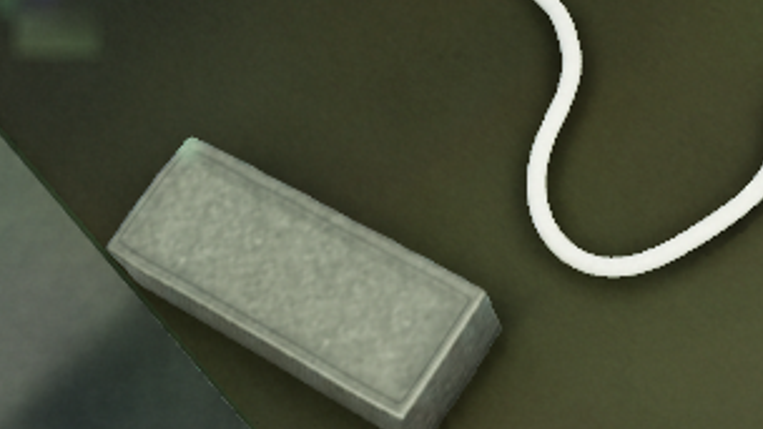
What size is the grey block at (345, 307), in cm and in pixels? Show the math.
Physical size ~ 12.9 cm
Edge pixels: (148, 190), (469, 381)
Apparent size = sqrt((469 - 148)**2 + (381 - 190)**2) = 374 px
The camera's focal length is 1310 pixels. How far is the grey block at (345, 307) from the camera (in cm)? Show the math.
Depth = focal length * physical size / apparent size = 1310 * 12.9 / 374 = 45.2 cm
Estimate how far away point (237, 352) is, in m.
0.451
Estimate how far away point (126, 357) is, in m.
1.313
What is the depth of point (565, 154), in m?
0.455
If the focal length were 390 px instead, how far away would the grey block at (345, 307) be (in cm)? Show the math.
Depth = focal length * physical size / apparent size = 390 * 12.9 / 374 = 13.5 cm
